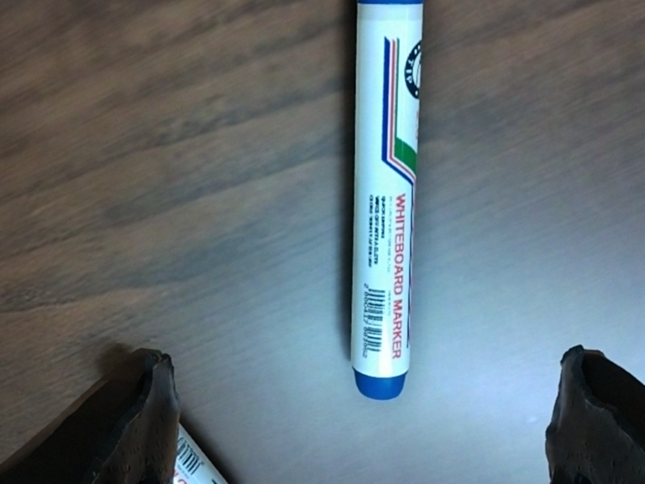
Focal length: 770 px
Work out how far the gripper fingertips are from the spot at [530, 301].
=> About 125 mm.
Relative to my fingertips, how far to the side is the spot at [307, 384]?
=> 12 mm to the left.
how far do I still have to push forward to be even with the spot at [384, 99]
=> About 96 mm.
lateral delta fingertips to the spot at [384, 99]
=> 6 mm to the right.
